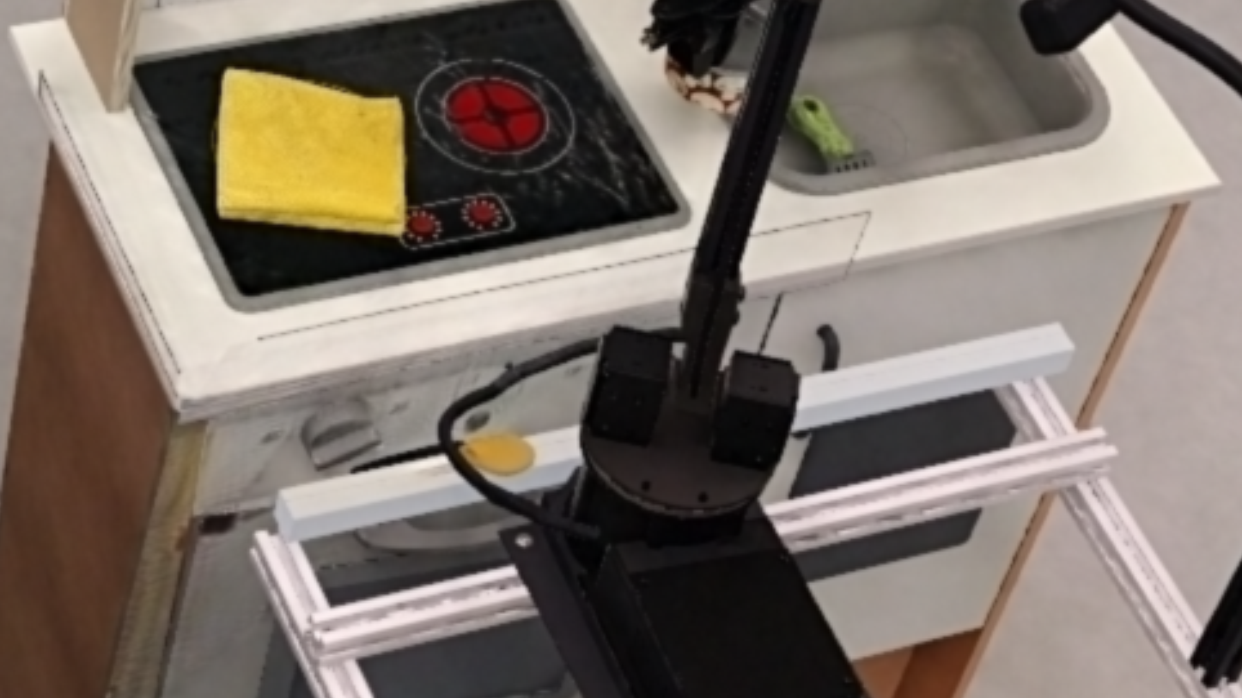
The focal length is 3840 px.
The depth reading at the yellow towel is 7 feet.
